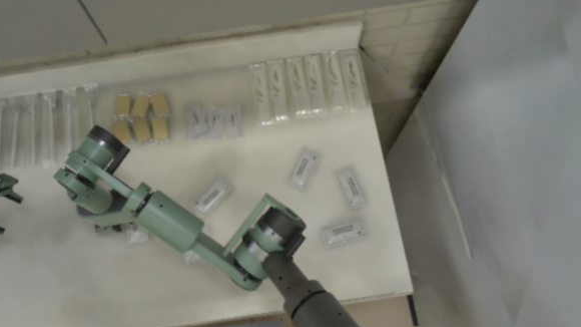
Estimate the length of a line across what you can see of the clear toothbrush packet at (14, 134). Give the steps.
True span ~ 20.7 cm
Edge pixels: (14, 175), (16, 93)
Apparent span = sqrt((16 - 14)**2 + (175 - 93)**2) = 82 px
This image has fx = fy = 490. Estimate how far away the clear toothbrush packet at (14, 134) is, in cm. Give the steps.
Depth = focal length * true span / apparent span = 490 * 20.7 / 82 = 123.7 cm
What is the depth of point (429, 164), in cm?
141.2
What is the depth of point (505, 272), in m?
1.031
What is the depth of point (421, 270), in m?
1.640
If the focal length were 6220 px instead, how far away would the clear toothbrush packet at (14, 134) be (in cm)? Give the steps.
Depth = focal length * true span / apparent span = 6220 * 20.7 / 82 = 1570.2 cm
